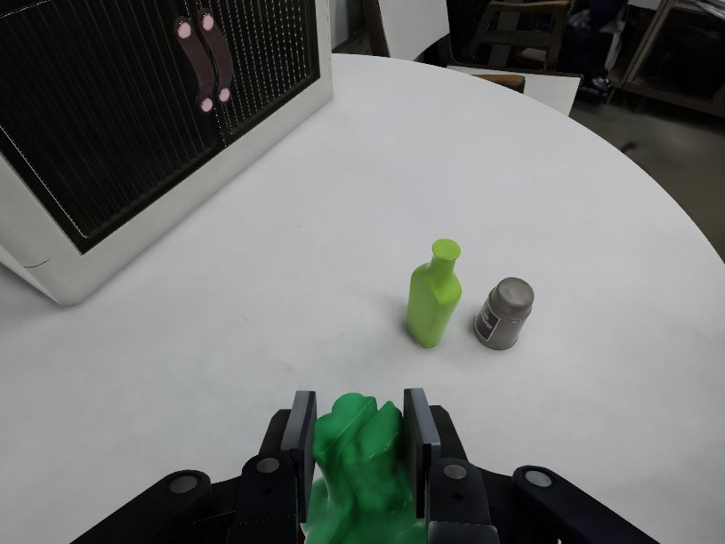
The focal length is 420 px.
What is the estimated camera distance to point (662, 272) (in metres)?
0.456

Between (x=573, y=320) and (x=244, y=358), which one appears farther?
(x=573, y=320)

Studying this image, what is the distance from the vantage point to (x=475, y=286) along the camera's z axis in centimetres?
44.0

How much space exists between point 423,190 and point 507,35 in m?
1.105

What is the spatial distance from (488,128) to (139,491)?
23.35 inches

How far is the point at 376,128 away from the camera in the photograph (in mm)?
603

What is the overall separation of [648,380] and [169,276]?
476 mm

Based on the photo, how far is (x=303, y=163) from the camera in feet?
1.813

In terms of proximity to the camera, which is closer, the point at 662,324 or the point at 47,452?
the point at 47,452

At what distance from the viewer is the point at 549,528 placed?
0.286 ft

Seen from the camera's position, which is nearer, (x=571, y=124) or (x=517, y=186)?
(x=517, y=186)

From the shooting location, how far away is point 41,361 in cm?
38.2

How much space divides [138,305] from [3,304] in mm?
131

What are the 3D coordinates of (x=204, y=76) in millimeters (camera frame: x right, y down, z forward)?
(-156, -194, 402)

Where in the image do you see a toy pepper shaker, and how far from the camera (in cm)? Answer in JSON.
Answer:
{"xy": [489, 330], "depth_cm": 38.0}

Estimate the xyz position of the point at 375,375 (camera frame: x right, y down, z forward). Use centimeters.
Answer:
(1.2, 9.2, 38.1)

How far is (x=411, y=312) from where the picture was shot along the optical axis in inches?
15.12

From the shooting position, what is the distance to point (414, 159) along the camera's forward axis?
56.2cm
